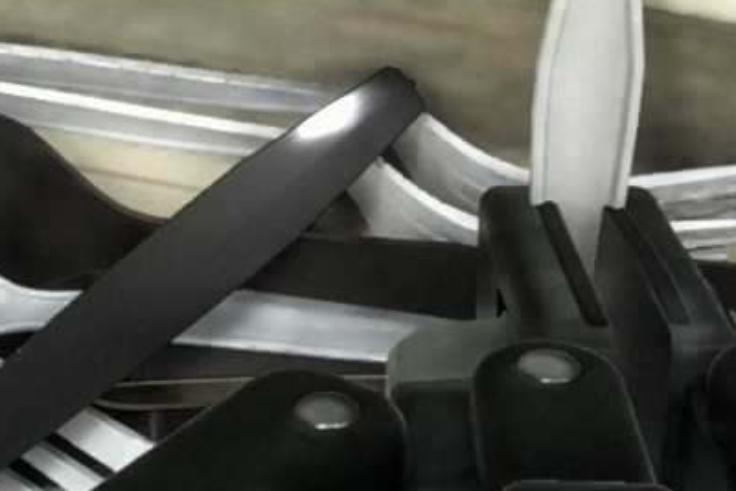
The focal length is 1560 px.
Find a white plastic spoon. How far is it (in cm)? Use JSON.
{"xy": [578, 162], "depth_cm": 15.6}
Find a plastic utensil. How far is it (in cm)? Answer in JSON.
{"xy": [96, 116], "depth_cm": 21.2}
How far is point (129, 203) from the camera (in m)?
0.219
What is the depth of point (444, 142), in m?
0.199
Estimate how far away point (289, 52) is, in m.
0.201
